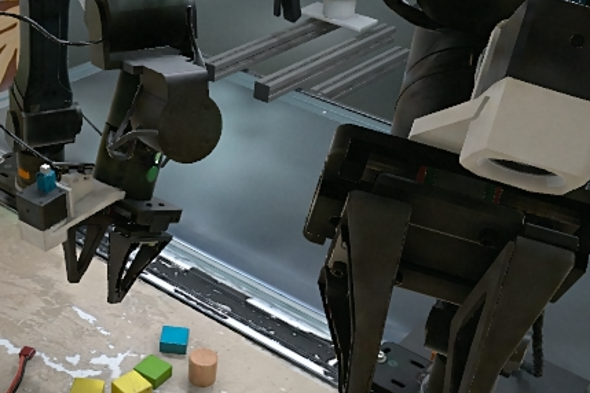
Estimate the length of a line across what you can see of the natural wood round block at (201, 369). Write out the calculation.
Physical size ≈ 4.0 cm
Endpoints: (201, 387), (203, 347)
Apparent size = √((203 − 201)² + (387 − 347)²) = 40 px
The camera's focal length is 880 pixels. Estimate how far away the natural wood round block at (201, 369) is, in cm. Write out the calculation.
Distance from the camera = focal length × physical size / apparent size = 880 × 4.0 / 40 = 88.0 cm
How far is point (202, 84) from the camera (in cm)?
67.8
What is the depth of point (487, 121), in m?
0.240
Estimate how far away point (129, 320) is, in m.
0.984
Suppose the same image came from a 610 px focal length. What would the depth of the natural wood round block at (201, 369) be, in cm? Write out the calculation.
Distance from the camera = focal length × physical size / apparent size = 610 × 4.0 / 40 = 61.0 cm
